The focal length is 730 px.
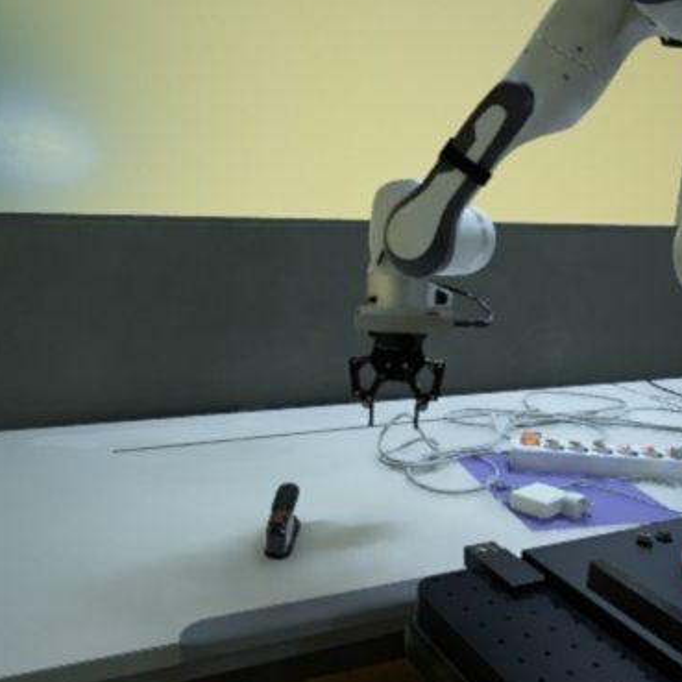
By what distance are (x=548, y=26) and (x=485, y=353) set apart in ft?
3.211

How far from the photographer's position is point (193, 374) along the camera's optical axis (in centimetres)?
150.7

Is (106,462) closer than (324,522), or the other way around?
(324,522)

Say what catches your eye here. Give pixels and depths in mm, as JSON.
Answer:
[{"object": "black stapler", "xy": [285, 503], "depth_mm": 978}, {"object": "purple paper sheet", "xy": [614, 501], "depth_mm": 1154}, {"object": "tangled white cables", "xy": [420, 464], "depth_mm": 1252}, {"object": "white power strip", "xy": [633, 457], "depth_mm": 1246}, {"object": "white charger", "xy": [577, 507], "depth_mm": 1079}]

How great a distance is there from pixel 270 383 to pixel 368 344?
238mm

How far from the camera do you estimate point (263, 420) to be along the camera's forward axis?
1.515 metres

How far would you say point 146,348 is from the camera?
1463 mm

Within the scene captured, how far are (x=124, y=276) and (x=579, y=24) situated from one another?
3.034 feet

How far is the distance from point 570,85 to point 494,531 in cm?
59.5

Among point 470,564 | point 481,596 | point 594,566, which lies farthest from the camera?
point 470,564

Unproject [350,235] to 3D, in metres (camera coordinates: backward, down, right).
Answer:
(-1.573, -0.222, 0.020)

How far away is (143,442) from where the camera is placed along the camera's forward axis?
53.51 inches

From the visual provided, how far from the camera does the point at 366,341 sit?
163.5 cm

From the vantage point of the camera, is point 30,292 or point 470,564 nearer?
point 470,564

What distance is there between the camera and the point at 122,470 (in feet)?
4.009

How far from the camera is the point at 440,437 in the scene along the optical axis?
1447 millimetres

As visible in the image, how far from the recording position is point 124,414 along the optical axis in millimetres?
1472

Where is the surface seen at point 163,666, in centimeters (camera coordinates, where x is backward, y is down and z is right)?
(-75.3, 34.2, -18.7)
